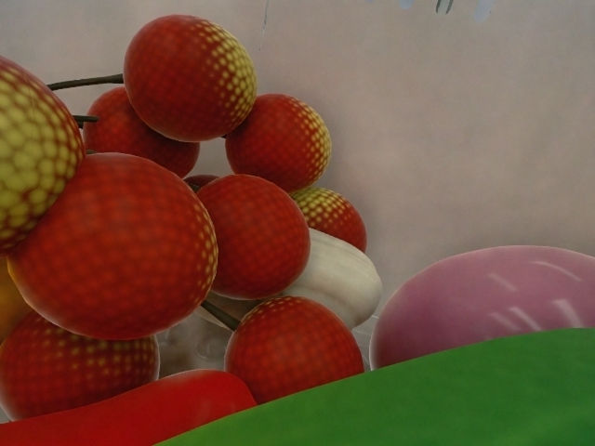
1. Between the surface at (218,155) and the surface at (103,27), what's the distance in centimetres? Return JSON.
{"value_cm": 7.3}
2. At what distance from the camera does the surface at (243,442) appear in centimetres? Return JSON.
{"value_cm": 3.8}
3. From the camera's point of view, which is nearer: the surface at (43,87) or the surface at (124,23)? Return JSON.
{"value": "surface at (43,87)"}
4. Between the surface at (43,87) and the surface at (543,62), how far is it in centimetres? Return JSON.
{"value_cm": 14.4}
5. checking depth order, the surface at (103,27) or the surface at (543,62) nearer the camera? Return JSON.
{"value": "surface at (543,62)"}
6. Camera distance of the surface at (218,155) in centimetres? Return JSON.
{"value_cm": 16.4}
